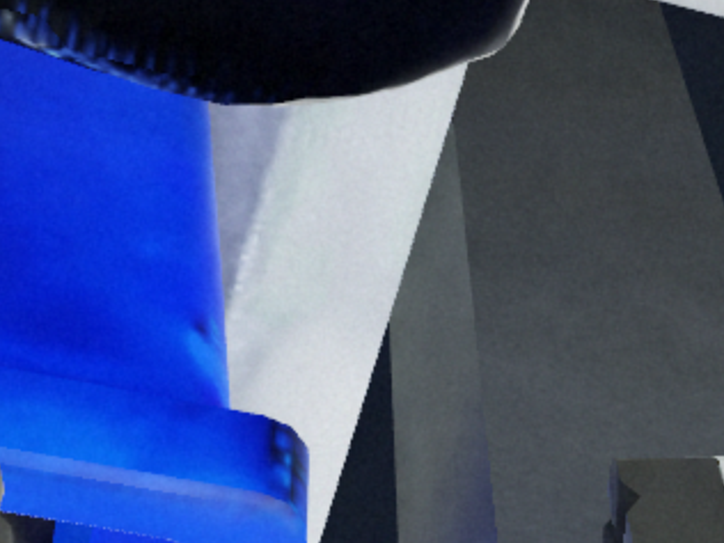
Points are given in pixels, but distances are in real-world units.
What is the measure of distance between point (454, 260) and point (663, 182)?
133 mm

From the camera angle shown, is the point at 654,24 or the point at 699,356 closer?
the point at 699,356

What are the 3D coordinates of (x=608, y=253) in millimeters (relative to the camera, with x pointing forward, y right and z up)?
(765, 116, 9)

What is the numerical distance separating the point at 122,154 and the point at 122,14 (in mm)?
37

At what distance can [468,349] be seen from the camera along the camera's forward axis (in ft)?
2.302

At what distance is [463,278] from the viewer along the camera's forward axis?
0.737 m

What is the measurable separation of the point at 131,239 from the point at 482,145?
453mm

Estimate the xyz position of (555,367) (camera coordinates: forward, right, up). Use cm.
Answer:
(68.7, 8.2, -4.1)

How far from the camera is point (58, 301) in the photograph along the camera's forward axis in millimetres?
351

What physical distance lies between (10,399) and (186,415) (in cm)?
3.3

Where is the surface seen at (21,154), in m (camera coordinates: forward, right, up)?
(0.403, -0.084, 0.029)

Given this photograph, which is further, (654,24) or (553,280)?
(654,24)

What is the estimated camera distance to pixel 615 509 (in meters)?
0.152

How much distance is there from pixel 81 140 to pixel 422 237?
1.490 feet

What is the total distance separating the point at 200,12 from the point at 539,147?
446mm

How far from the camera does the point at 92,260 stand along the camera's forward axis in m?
0.370

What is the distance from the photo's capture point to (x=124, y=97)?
0.445 meters

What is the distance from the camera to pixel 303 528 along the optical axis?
0.981 feet

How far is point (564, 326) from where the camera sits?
28.01 inches

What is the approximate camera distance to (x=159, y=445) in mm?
296
